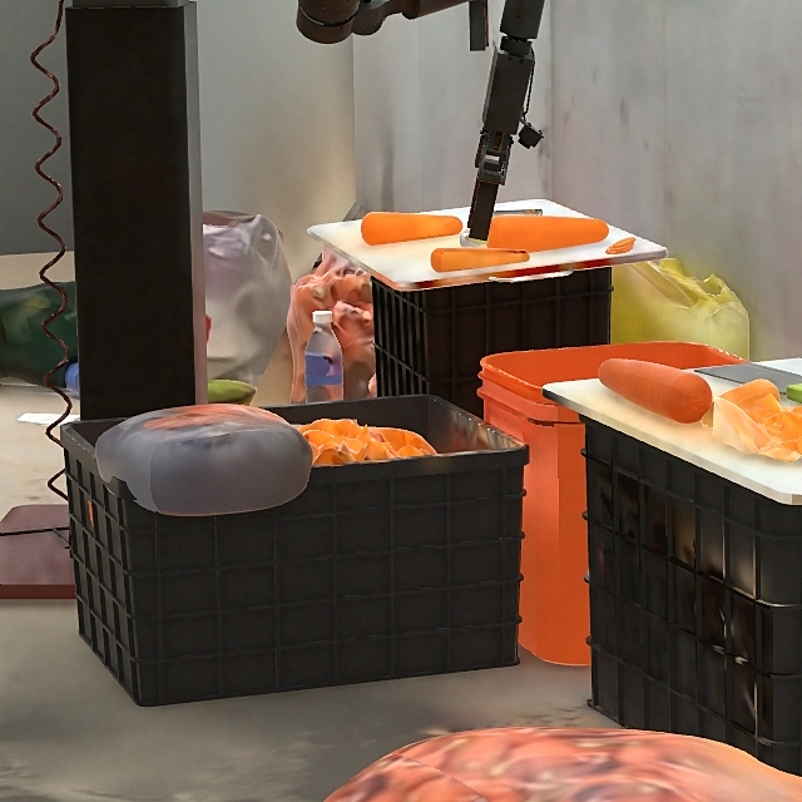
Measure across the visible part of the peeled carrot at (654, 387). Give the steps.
Actual span ≈ 5.1 cm
Opposite edges: (647, 409), (662, 364)
Span in the image = √((662 - 647)² + (409 - 364)²) = 47 px
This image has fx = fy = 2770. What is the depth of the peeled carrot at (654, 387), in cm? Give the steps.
Distance from the camera = focal length · actual span / span in the image = 2770 · 5.1 / 47 = 300.6 cm
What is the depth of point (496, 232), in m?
3.537
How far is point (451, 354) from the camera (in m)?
3.621
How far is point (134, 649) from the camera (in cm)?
318.2
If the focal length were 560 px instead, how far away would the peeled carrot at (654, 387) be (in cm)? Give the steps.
Distance from the camera = focal length · actual span / span in the image = 560 · 5.1 / 47 = 60.8 cm
